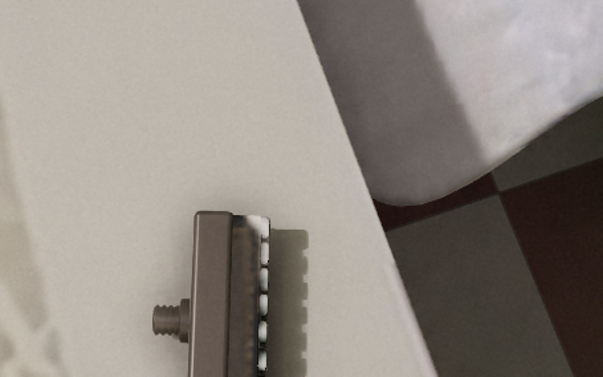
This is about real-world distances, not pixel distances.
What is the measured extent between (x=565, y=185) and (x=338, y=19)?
0.315 metres

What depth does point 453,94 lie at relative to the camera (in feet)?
0.992

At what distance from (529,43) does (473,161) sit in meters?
0.035

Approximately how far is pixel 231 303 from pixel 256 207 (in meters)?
0.025

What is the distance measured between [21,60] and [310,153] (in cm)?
6.3

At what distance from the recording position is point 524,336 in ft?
1.874

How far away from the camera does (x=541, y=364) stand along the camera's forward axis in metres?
0.568

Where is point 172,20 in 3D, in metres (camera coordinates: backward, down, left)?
(-0.237, -0.035, 0.027)

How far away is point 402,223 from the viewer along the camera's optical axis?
1.916 ft

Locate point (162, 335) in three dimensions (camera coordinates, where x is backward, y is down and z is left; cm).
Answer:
(-21.3, 2.7, 2.6)

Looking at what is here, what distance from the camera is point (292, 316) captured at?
0.727ft

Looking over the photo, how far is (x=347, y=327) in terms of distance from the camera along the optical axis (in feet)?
0.727

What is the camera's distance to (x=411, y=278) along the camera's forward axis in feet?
1.892

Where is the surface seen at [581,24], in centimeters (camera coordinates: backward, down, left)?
(-30.7, -4.4, -7.4)

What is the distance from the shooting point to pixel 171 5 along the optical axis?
23.8 cm

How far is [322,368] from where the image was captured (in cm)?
21.9
